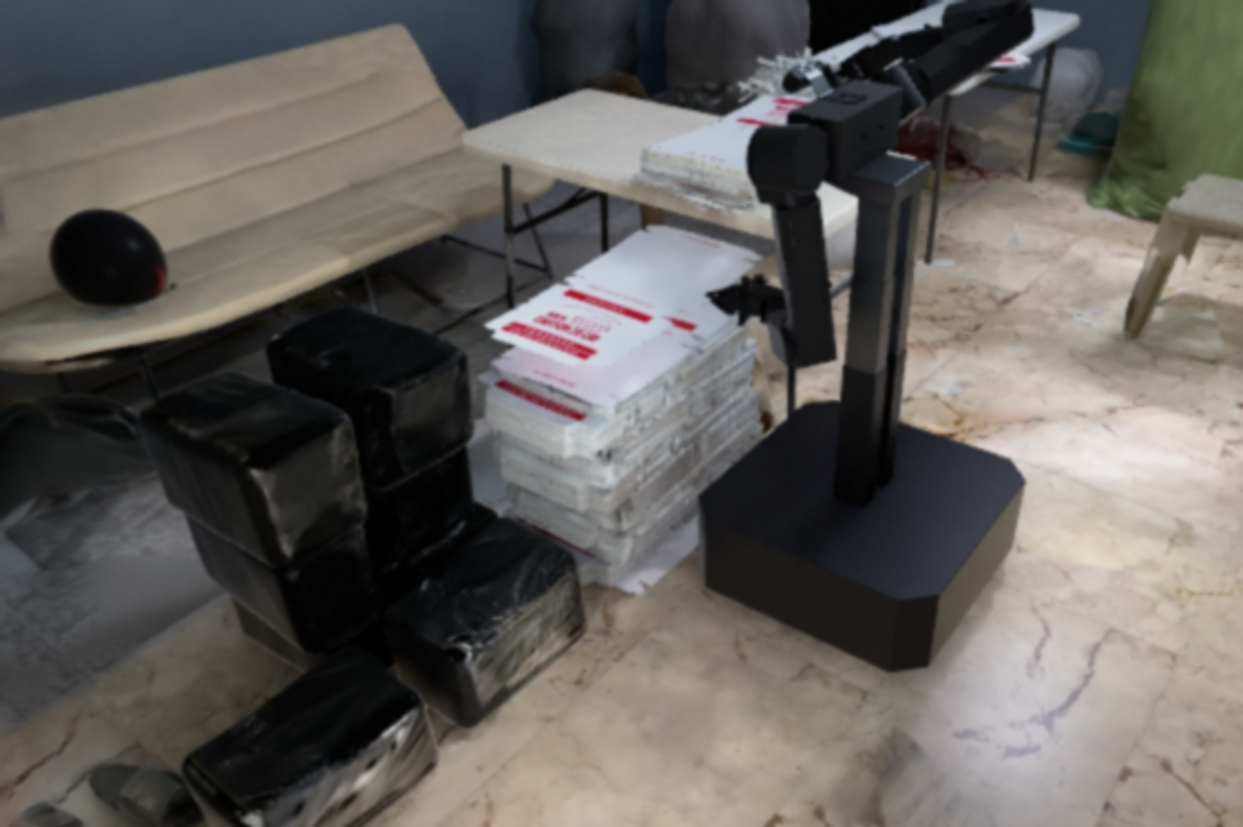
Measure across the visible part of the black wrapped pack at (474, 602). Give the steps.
True size: about 31.2 cm
Edges: (442, 564), (535, 675)
Size in the image = sqrt((535 - 442)^2 + (675 - 564)^2) = 145 px
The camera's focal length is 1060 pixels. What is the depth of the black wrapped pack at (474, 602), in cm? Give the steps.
Depth = focal length * true size / size in the image = 1060 * 31.2 / 145 = 228.1 cm
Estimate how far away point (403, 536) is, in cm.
226.1
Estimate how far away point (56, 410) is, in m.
2.741
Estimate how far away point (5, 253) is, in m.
2.907
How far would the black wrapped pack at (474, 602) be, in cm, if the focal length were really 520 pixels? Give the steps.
Depth = focal length * true size / size in the image = 520 * 31.2 / 145 = 111.9 cm
